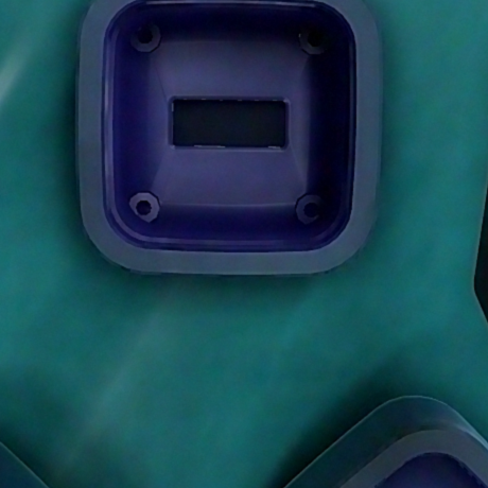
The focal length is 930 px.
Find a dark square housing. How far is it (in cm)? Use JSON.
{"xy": [266, 172], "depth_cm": 10.8}
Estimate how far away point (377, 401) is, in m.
0.114
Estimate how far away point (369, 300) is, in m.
0.113
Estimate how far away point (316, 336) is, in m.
0.114
